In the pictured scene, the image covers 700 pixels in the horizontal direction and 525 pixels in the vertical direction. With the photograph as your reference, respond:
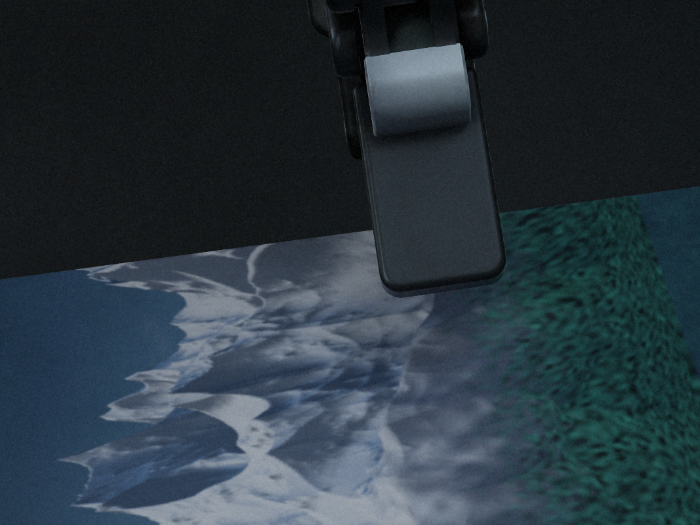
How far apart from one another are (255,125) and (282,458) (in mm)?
254

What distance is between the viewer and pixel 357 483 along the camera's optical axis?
397 millimetres

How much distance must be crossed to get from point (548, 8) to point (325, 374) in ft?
0.88

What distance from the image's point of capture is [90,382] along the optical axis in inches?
16.76

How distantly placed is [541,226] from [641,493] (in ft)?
0.26

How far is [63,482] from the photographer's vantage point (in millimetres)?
404

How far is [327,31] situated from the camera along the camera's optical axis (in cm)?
46.2

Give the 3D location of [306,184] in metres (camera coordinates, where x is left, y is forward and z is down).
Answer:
(0.012, 0.634, -0.021)

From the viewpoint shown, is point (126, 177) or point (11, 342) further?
point (126, 177)

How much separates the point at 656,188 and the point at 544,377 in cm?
22.1

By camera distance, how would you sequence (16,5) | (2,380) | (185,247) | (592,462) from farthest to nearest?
(16,5) > (185,247) > (2,380) > (592,462)

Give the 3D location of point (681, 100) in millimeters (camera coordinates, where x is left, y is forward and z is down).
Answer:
(-91, 643, -45)

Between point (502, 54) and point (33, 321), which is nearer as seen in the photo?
point (33, 321)

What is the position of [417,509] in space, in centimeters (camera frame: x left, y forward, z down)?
(-1.1, 39.0, 4.1)

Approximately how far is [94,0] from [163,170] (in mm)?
66

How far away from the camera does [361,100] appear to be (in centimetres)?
40.7

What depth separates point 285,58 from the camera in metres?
0.66

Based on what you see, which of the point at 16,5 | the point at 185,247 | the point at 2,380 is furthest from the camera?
the point at 16,5

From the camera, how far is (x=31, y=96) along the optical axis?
0.66 metres

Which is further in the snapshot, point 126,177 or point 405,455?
point 126,177

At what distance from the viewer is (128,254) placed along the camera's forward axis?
625mm

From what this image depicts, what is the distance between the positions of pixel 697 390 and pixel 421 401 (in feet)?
0.16

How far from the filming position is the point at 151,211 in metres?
0.63
